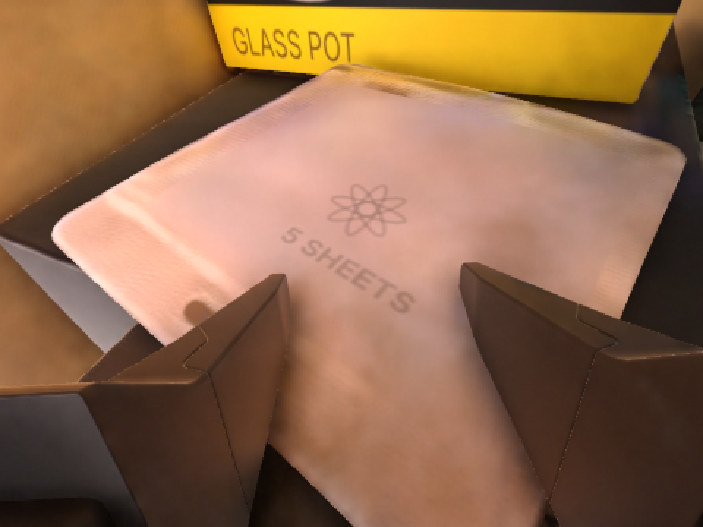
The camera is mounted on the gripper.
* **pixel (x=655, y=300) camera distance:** 5 in
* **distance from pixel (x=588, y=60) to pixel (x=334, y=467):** 9 in
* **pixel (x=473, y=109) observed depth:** 7 in
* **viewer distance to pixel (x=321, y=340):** 4 in
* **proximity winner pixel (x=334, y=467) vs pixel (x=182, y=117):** Pixel (x=334, y=467)
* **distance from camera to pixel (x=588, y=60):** 8 in
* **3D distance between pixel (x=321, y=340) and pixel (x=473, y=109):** 5 in
